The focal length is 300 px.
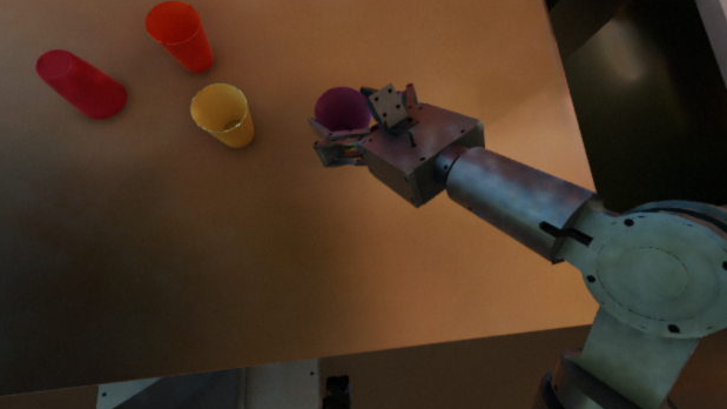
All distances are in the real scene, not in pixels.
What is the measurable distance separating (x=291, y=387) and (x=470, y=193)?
82.5cm

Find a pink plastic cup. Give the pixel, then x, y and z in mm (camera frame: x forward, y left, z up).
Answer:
[108,101], at (473, 402, 164)

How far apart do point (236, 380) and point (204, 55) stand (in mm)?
756

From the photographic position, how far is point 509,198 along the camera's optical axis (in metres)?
0.179

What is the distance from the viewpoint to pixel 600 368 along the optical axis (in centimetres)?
18.5

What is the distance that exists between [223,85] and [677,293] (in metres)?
0.505

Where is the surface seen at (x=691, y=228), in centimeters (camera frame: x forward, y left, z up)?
(12.4, -14.1, -1.0)

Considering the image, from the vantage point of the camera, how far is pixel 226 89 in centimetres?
44.2

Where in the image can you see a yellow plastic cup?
(226, 112)

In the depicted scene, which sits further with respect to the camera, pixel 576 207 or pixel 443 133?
pixel 443 133

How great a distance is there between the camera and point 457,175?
211 millimetres

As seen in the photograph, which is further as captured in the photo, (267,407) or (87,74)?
(267,407)

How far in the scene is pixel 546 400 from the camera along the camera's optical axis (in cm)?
19.7

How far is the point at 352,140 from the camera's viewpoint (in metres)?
0.300

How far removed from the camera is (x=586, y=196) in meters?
0.156

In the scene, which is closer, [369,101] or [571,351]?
[571,351]

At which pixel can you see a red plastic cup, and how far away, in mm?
(181, 28), 494 mm

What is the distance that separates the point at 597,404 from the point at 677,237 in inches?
4.22

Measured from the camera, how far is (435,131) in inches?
9.98

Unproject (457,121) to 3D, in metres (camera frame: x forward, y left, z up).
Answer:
(0.252, -0.082, 0.072)
